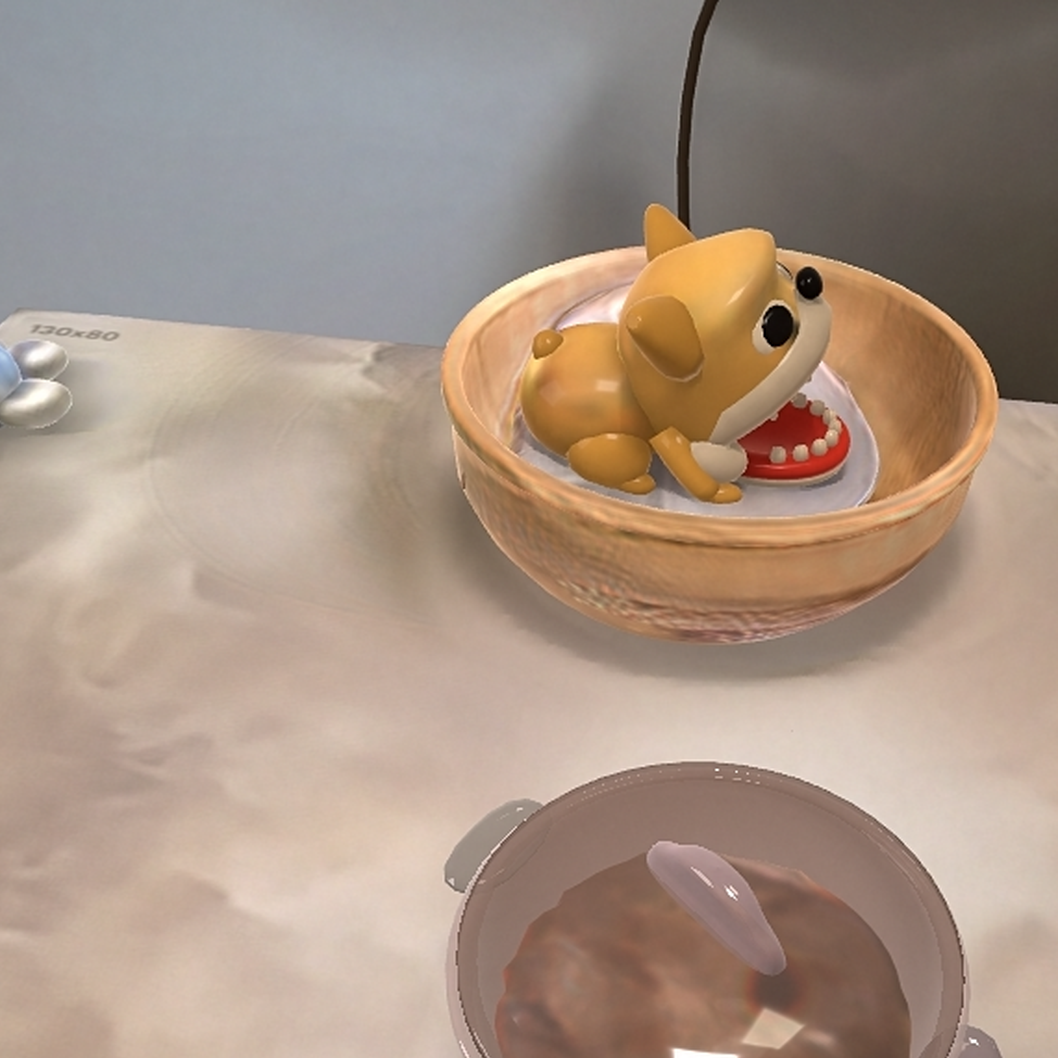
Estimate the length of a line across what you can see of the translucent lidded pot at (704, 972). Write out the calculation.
Physical span: about 15.1 cm
Edges: (458, 972), (963, 972)
Apparent span = 963 - 458 = 505 px
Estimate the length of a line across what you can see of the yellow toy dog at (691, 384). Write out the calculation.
Physical span: about 11.1 cm
Edges: (670, 471), (730, 231)
Apparent span = sqrt((730 - 670)^2 + (471 - 231)^2) = 247 px
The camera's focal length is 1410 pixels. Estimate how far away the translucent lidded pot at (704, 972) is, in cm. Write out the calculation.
Distance from the camera = focal length * physical span / apparent span = 1410 * 15.1 / 505 = 42.2 cm
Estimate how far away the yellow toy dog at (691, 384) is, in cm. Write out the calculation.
Distance from the camera = focal length * physical span / apparent span = 1410 * 11.1 / 247 = 63.4 cm
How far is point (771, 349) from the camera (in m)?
0.616
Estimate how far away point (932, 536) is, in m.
0.610
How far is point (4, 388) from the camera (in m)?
0.745
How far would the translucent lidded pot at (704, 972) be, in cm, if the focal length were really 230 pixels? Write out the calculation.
Distance from the camera = focal length * physical span / apparent span = 230 * 15.1 / 505 = 6.9 cm
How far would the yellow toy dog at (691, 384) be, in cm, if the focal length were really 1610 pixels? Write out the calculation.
Distance from the camera = focal length * physical span / apparent span = 1610 * 11.1 / 247 = 72.4 cm
